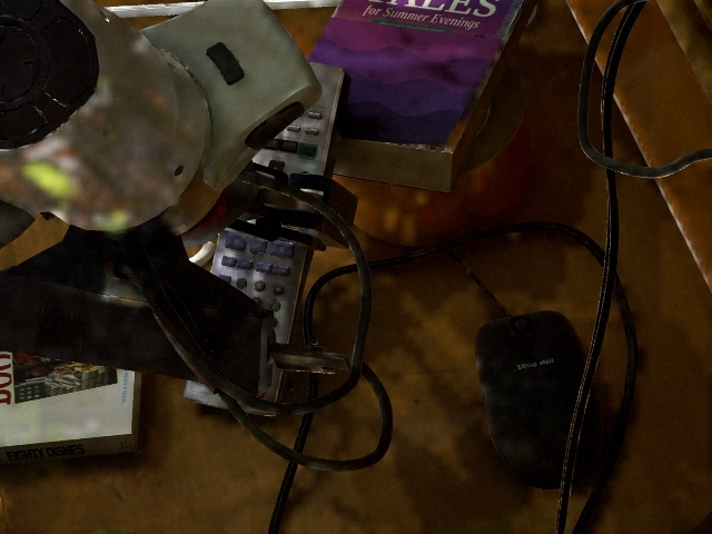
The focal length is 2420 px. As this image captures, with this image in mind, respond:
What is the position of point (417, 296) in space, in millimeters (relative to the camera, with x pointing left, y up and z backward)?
(-34, -16, -1318)

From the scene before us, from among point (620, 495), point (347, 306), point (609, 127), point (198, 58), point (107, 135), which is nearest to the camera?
point (609, 127)

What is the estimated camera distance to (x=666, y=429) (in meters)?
1.23

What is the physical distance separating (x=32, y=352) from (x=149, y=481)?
0.503 ft

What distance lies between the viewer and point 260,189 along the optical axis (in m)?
1.18

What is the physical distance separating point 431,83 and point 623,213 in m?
0.13

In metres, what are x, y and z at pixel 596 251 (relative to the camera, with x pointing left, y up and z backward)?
(-0.131, 0.008, -1.317)

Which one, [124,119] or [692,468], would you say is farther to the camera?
[692,468]

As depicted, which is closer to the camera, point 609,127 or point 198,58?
point 609,127

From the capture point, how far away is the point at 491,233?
133.0 centimetres

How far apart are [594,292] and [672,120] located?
460 millimetres

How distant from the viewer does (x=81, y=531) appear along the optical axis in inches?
48.75

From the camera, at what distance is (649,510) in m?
1.20

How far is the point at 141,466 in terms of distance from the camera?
126.2 centimetres

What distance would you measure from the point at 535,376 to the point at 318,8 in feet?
1.19

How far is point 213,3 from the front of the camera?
1099 mm

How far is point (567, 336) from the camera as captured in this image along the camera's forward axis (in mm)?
1250
